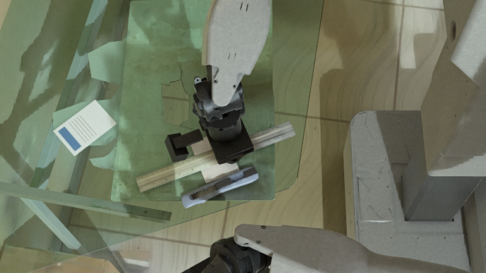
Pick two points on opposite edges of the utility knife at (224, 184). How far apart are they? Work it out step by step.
Physical size: about 14.5 cm
Endpoints: (182, 202), (256, 171)
Apparent size = sqrt((256 - 182)^2 + (202 - 171)^2) = 80 px
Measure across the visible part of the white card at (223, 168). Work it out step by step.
Physical size: about 6.6 cm
Endpoints: (203, 176), (237, 164)
Apparent size = sqrt((237 - 203)^2 + (176 - 164)^2) = 36 px
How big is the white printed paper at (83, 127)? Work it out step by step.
Physical size: about 9.9 cm
Endpoints: (63, 143), (105, 111)
Apparent size = sqrt((105 - 63)^2 + (143 - 111)^2) = 53 px
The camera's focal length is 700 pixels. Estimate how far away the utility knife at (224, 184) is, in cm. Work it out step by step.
Distance from the camera = focal length * physical size / apparent size = 700 * 14.5 / 80 = 126.9 cm
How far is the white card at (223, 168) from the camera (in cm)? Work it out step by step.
Distance from the camera = focal length * physical size / apparent size = 700 * 6.6 / 36 = 128.3 cm
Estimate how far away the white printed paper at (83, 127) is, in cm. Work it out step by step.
Distance from the camera = focal length * physical size / apparent size = 700 * 9.9 / 53 = 130.8 cm
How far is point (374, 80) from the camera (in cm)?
218.9
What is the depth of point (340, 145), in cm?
210.1
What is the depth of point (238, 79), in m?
1.050
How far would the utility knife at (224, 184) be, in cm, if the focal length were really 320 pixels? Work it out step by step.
Distance from the camera = focal length * physical size / apparent size = 320 * 14.5 / 80 = 58.0 cm
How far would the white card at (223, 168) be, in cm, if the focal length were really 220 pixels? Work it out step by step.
Distance from the camera = focal length * physical size / apparent size = 220 * 6.6 / 36 = 40.3 cm
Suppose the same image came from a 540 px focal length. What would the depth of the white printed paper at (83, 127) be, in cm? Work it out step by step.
Distance from the camera = focal length * physical size / apparent size = 540 * 9.9 / 53 = 100.9 cm
